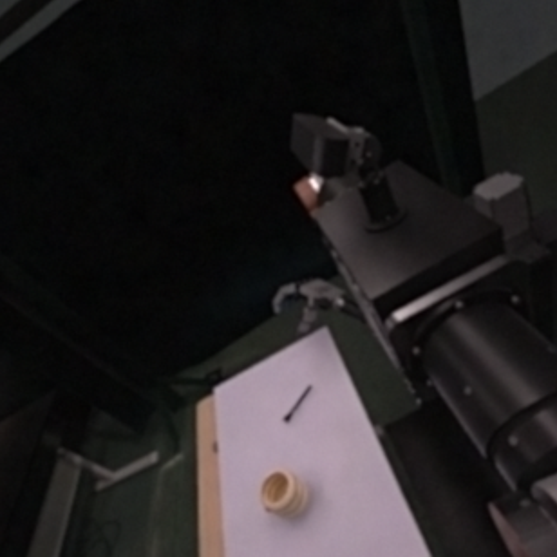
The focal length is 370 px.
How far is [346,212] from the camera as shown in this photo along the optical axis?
668mm

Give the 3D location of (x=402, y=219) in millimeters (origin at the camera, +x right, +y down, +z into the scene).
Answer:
(193, -77, 560)

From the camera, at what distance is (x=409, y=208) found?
22.69 inches

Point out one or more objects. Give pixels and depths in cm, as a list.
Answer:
- cream ribbed cup (288, 498): 82.2 cm

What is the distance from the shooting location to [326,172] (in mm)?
463

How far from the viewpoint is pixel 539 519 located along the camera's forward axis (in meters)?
0.254

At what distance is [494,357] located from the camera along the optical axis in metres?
0.372

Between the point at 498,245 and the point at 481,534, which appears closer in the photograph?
the point at 498,245

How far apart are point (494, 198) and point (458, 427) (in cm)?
89.6

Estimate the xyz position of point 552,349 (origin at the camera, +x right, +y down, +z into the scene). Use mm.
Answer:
(296, 79, 366)

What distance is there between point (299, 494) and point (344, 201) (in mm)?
696

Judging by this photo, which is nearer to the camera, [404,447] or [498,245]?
[498,245]

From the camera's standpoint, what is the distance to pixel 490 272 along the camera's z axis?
42.9cm

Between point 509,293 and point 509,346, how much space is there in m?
0.090

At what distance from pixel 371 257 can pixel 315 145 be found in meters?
0.170

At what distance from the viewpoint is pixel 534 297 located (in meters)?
0.622

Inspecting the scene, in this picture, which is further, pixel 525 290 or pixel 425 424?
pixel 425 424

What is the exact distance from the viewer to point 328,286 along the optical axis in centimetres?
120.6
